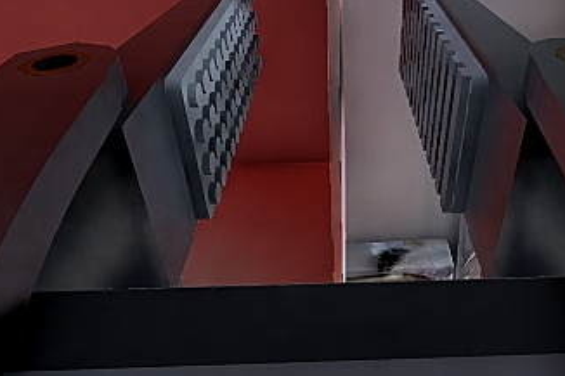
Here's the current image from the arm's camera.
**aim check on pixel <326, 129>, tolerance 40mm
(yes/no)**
No

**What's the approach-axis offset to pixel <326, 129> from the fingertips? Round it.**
0.09m from the fingertips.

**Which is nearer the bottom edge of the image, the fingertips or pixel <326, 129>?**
Pixel <326, 129> is closer to the bottom edge than the fingertips.

